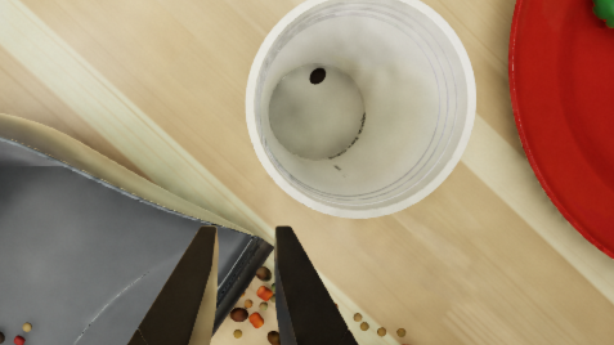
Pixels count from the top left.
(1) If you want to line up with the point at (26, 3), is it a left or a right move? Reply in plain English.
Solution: The lateral correction needed for the point at (26, 3) is to the left.
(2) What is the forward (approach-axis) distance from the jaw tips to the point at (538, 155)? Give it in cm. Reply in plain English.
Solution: Depth-wise, along the approach, the point at (538, 155) lies in front of the fingers by 11.7 cm.
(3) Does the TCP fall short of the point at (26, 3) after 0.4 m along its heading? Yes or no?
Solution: no
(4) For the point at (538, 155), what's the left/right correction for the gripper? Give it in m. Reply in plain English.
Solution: The left/right displacement of the point at (538, 155) relative to the tool tip is 0.157 m right.
